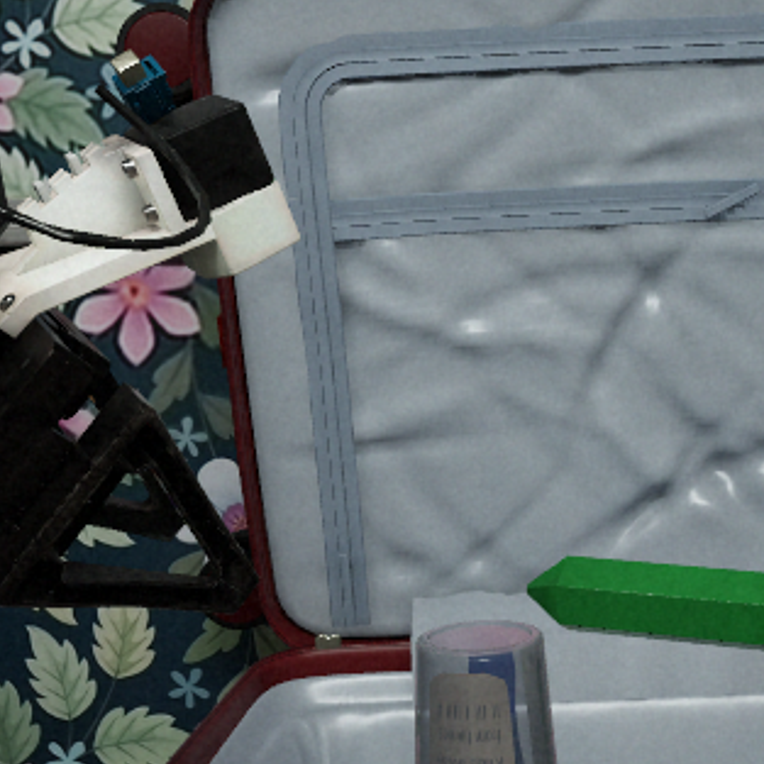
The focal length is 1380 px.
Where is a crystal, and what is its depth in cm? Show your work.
Location: (609, 609)
Edge pixels: (653, 638), (660, 564)
Span in the image = √((660 − 653)² + (638 − 564)²) = 74 px
Physical span ≈ 2.9 cm
Depth = focal length × physical span / span in the image = 1380 × 2.9 / 74 = 54.1 cm
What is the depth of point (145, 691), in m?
0.979
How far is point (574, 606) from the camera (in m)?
0.546
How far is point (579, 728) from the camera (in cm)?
81.1
